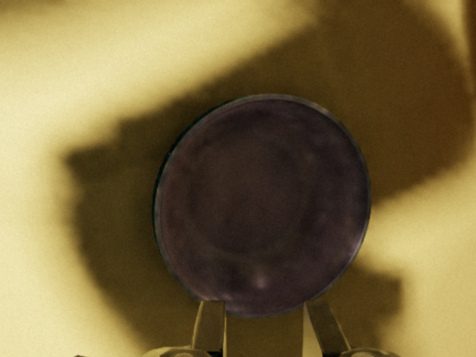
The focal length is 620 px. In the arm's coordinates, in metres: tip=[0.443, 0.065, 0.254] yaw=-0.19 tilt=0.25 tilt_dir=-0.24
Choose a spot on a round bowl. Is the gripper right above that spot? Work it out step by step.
Round bowl: at (224, 195)
Where the gripper would land: (167, 213)
Offset right in the image ~ 0.034 m
Offset up in the image ~ 0.007 m
Image right, in the arm's axes = (cos(yaw), sin(yaw)) = (cos(-0.19), sin(-0.19)) = (0.982, -0.189)
Image up, in the arm's axes = (-sin(yaw), cos(yaw)) = (0.189, 0.982)
Move = offset right * image right + offset up * image up = 0.034 * (0.982, -0.189) + 0.007 * (0.189, 0.982) = (0.035, 0.000) m
Target = tip + move = (0.443, 0.065) + (0.035, 0.000) = (0.478, 0.065) m
Length of the move = sqrt(0.035**2 + 0.000**2) = 0.035 m
Lined up (within 0.02 m)? 0.035 >= 0.02, so no
